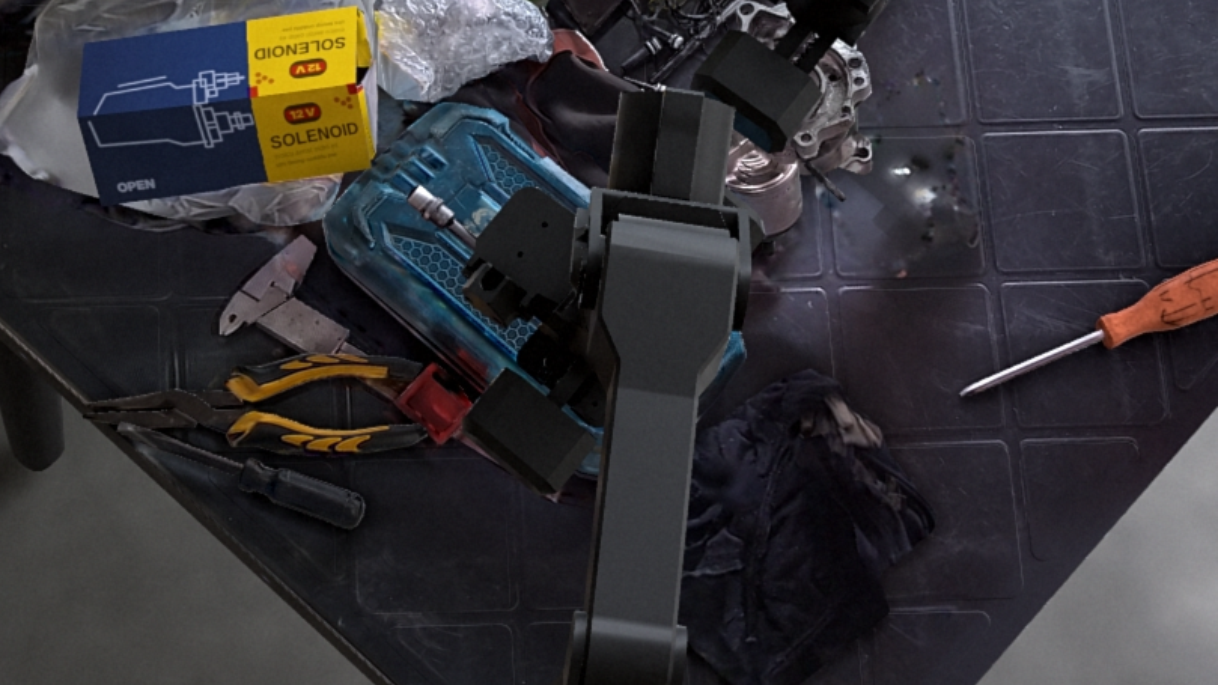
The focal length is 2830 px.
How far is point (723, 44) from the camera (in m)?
1.522
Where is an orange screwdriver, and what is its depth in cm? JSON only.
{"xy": [1191, 298], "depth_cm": 173.0}
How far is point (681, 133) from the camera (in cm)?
135.4
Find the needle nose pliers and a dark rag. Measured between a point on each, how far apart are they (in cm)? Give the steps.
Needle nose pliers: at (294, 435), depth ≈ 167.6 cm
Dark rag: at (791, 572), depth ≈ 166.3 cm
Difference in the image plane ≈ 30.3 cm
Depth difference = 167.6 − 166.3 = 1.3 cm
Total distance = √(difference in the image plane² + depth difference²) = √(30.3² + 1.3²) = 30.3 cm
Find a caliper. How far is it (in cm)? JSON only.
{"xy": [283, 312], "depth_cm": 171.0}
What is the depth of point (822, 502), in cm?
167.9
